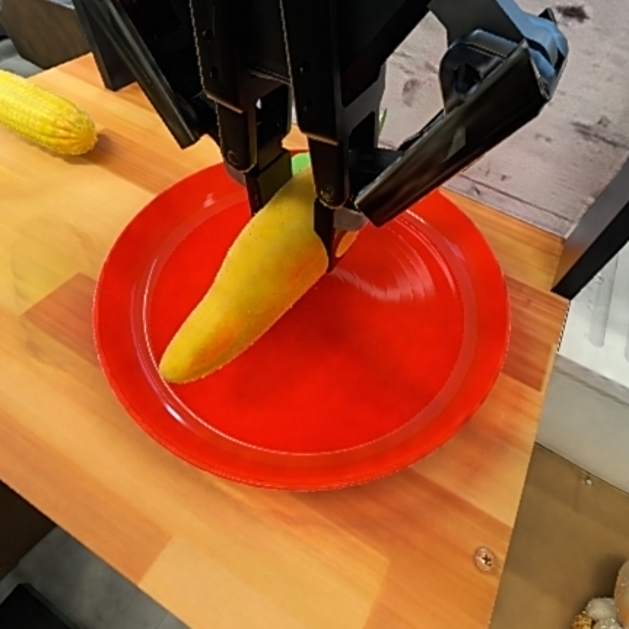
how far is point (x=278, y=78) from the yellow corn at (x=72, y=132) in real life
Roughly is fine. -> 7 inches
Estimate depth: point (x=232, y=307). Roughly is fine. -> 5 inches
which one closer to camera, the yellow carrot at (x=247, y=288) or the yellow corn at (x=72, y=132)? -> the yellow carrot
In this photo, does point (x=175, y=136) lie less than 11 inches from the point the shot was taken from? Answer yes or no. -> yes
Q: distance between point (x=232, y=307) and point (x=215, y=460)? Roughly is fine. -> 2 inches
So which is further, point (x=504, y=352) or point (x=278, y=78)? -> point (x=504, y=352)
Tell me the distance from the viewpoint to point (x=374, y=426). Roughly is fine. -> 6 inches
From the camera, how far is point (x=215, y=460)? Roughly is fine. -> 6 inches
